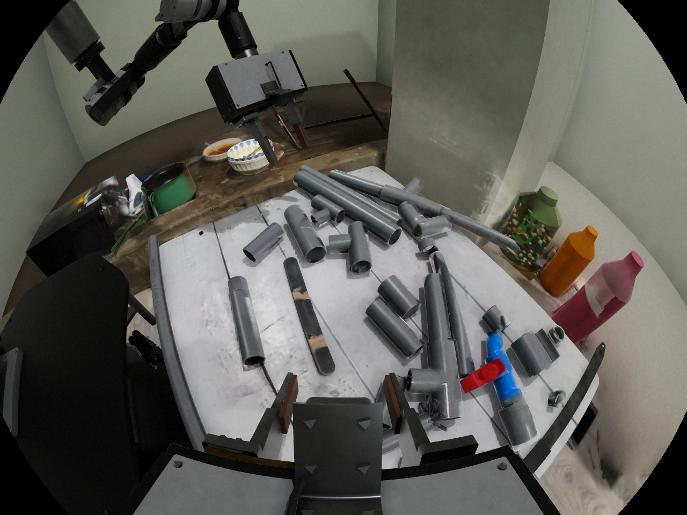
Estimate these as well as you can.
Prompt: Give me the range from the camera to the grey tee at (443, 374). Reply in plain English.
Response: From the viewpoint of this photo, the grey tee at (443, 374) is 232 mm away.

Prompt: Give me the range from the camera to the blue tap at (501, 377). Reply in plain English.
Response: From the viewpoint of this photo, the blue tap at (501, 377) is 228 mm away.

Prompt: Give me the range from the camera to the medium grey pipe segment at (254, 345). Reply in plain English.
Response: From the viewpoint of this photo, the medium grey pipe segment at (254, 345) is 261 mm away.

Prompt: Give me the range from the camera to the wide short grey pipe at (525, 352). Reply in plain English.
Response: From the viewpoint of this photo, the wide short grey pipe at (525, 352) is 242 mm away.

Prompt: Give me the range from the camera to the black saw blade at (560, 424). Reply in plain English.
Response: From the viewpoint of this photo, the black saw blade at (560, 424) is 193 mm away.

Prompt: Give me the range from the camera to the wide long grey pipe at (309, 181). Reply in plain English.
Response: From the viewpoint of this photo, the wide long grey pipe at (309, 181) is 458 mm away.

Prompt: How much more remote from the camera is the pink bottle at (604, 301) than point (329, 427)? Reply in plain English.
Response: The front-to-back separation from point (329, 427) back to the pink bottle at (604, 301) is 307 mm.

